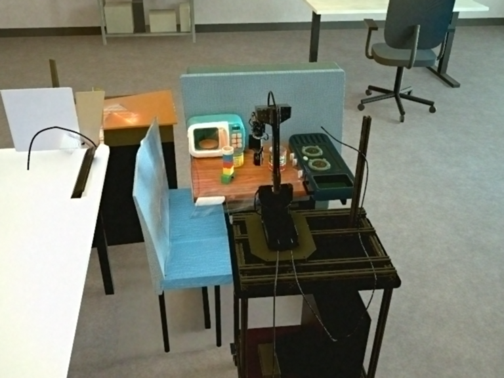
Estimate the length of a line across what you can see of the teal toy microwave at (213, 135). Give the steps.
True size ~ 22.9 cm
Opposite edges: (187, 137), (244, 133)
Apparent size = sqrt((244 - 187)**2 + (137 - 133)**2) = 57 px
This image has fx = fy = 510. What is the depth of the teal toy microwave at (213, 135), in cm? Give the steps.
Distance from the camera = focal length * true size / apparent size = 510 * 22.9 / 57 = 204.9 cm
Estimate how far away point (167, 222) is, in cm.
210.2
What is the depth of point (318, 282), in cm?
152.8
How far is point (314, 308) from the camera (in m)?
1.746
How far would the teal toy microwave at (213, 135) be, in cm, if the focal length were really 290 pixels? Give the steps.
Distance from the camera = focal length * true size / apparent size = 290 * 22.9 / 57 = 116.5 cm
